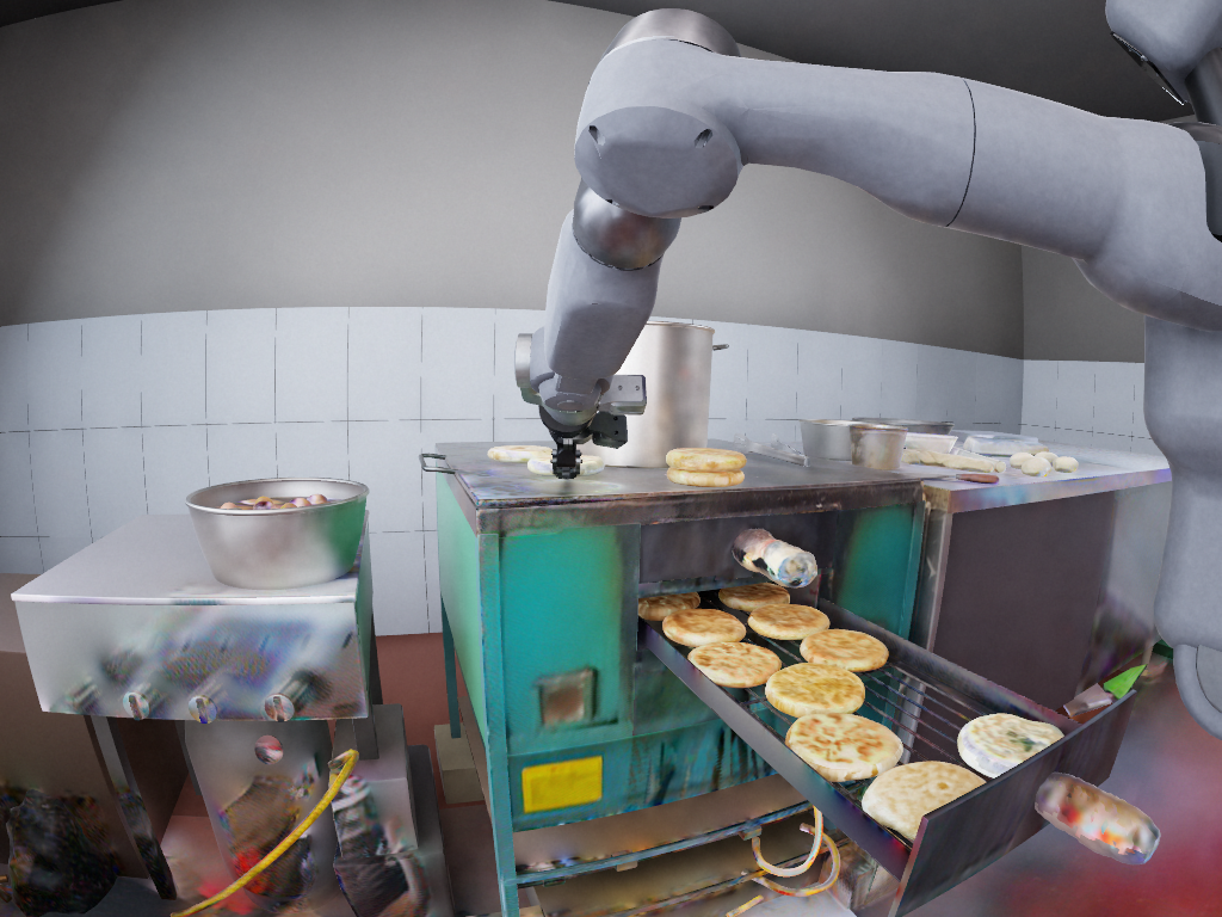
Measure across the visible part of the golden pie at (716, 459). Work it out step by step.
Real size ≈ 11.8 cm
Edge pixels: (665, 459), (746, 459)
Apparent size = 746 - 665 = 81 px
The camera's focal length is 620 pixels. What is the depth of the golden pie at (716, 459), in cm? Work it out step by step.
Distance = focal length × real size / apparent size = 620 × 11.8 / 81 = 90.3 cm
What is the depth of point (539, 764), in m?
0.814
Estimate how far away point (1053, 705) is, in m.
1.301
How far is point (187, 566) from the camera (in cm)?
84.7
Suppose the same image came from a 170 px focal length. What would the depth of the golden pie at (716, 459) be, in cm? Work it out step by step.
Distance = focal length × real size / apparent size = 170 × 11.8 / 81 = 24.8 cm
